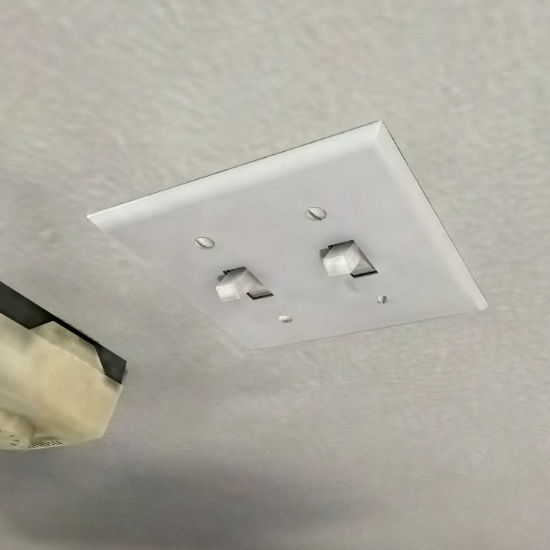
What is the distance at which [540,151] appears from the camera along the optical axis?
7.32 inches

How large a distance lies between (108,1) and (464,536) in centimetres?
59.5

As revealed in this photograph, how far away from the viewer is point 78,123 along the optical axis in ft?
0.638

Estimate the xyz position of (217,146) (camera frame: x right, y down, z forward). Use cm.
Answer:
(-1.8, -4.1, 19.7)

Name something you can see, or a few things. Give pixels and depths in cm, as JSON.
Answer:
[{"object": "light switch plate", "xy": [282, 238], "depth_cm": 22.8}]

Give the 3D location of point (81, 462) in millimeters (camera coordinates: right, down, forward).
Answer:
(-147, 141, 510)

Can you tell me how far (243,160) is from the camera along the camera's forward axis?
202mm

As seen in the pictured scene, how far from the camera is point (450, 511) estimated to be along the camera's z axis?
1.775 feet

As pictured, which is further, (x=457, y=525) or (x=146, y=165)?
(x=457, y=525)

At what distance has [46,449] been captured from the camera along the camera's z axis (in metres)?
0.489

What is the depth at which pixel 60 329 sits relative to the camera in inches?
11.89

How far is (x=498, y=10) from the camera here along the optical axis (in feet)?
0.483

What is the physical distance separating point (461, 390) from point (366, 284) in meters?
0.123

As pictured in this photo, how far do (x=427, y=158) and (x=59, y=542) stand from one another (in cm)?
76.4

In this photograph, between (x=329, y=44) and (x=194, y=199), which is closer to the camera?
(x=329, y=44)

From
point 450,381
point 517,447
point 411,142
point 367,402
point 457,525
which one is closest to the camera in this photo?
point 411,142

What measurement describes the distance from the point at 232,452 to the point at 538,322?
10.07 inches

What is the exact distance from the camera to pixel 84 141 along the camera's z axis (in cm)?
20.1
